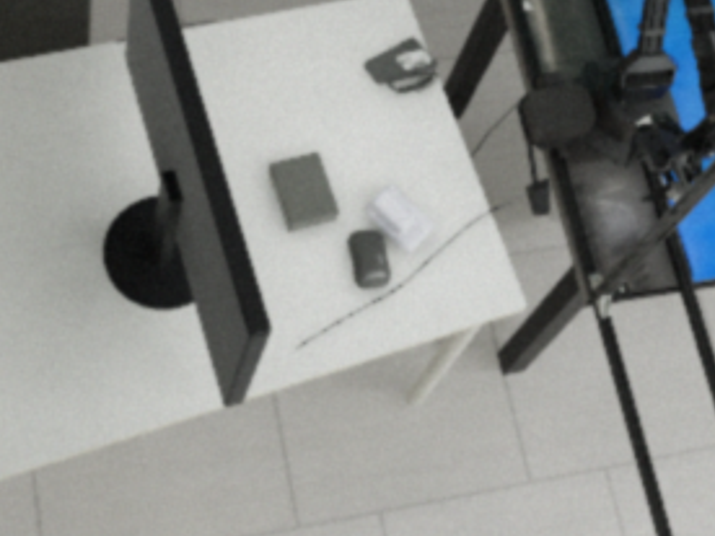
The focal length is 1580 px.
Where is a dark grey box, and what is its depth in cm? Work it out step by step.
Location: (306, 172)
Edges: (292, 158), (314, 224)
Span in the image = sqrt((314 - 292)**2 + (224 - 158)**2) = 70 px
Real span ~ 12.4 cm
Distance = focal length * real span / span in the image = 1580 * 12.4 / 70 = 279.9 cm
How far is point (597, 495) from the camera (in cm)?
334.2
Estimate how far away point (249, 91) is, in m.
2.80
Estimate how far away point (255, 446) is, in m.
3.24
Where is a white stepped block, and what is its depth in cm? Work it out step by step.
Location: (408, 229)
Edges: (376, 194), (421, 240)
Span in the image = sqrt((421 - 376)**2 + (240 - 194)**2) = 64 px
Real span ~ 11.5 cm
Distance = focal length * real span / span in the image = 1580 * 11.5 / 64 = 283.9 cm
